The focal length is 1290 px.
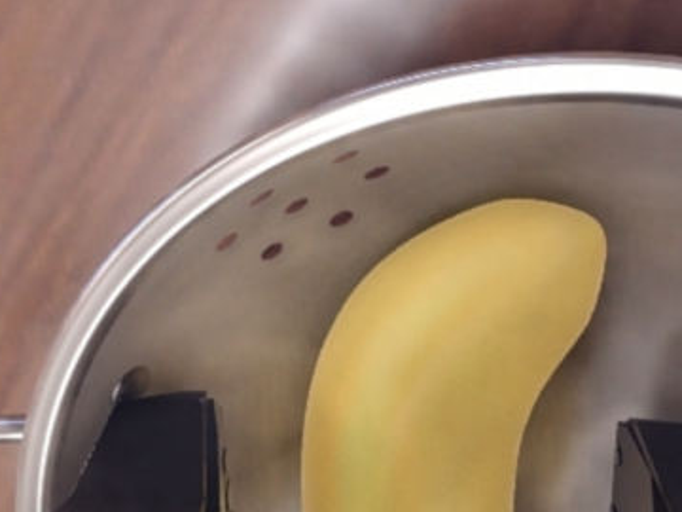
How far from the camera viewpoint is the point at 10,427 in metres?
0.12

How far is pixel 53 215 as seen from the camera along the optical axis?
15.0 centimetres

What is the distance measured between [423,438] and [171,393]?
0.083 feet

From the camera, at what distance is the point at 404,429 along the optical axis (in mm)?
118

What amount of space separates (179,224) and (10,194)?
0.168 feet

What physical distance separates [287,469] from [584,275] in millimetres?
45

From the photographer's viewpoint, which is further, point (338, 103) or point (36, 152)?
point (36, 152)

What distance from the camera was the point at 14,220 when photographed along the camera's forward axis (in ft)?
0.49

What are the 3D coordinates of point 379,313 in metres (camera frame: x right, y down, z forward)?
(0.004, 0.005, 0.119)

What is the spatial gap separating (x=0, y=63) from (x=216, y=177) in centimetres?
5.2

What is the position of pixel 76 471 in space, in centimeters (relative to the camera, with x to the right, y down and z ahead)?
(-2.5, 2.1, 12.3)

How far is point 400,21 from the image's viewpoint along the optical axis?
132mm

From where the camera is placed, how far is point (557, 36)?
129mm

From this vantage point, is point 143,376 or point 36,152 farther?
point 36,152

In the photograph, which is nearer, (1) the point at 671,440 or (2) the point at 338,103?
(2) the point at 338,103

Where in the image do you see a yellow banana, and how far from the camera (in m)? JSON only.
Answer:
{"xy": [408, 478], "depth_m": 0.120}

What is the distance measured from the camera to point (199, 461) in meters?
0.11

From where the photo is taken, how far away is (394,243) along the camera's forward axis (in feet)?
0.42
